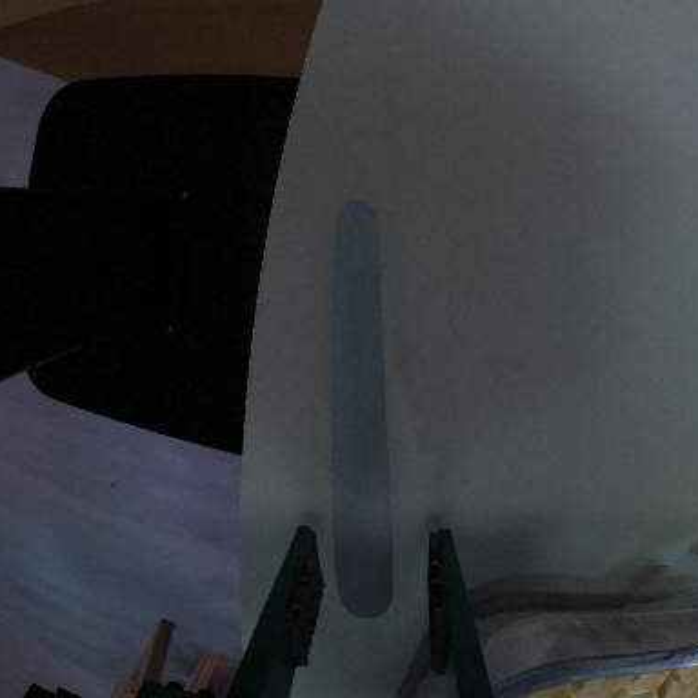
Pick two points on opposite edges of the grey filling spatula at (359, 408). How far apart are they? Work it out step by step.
Actual size ≈ 1.8 cm
Edges: (330, 410), (384, 408)
Size in the image = √((384 − 330)² + (410 − 408)²) = 54 px
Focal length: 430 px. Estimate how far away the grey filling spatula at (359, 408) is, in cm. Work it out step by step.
Depth = focal length × actual size ÷ size in the image = 430 × 1.8 ÷ 54 = 14.3 cm
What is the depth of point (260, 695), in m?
0.07
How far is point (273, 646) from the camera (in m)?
0.09
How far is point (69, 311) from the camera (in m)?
0.29
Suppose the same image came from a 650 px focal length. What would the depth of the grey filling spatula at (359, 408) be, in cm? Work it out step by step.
Depth = focal length × actual size ÷ size in the image = 650 × 1.8 ÷ 54 = 21.7 cm
